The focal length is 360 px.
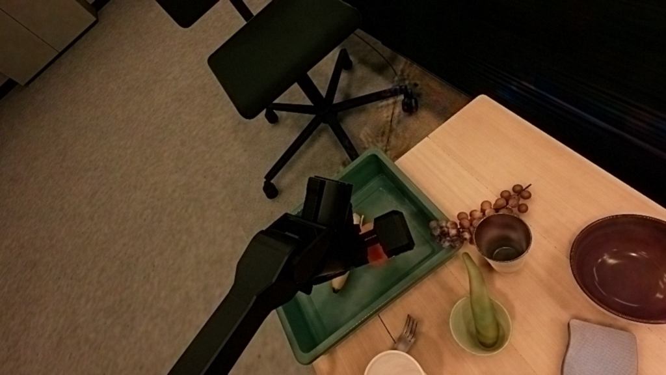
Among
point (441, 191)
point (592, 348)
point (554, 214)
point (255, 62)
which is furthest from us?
point (255, 62)

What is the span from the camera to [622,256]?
51.4 centimetres

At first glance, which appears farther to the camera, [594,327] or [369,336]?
[369,336]

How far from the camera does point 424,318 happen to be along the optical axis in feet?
1.977

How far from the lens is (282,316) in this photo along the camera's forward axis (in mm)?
644

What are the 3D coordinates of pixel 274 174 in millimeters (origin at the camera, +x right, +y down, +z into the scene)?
(-242, -55, 1472)

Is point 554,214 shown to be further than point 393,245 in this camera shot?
Yes

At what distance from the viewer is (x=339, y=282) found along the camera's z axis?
0.675m

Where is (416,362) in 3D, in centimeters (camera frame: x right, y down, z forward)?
(11.1, 23.3, 47.6)

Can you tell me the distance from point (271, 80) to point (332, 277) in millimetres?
706

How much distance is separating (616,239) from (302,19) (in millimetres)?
1025

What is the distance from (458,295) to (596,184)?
0.288 m

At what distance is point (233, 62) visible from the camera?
122.6 centimetres

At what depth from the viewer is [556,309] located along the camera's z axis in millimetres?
526

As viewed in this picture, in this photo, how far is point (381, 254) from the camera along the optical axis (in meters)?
0.591

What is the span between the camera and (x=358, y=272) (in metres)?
0.692

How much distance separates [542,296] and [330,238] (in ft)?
1.169
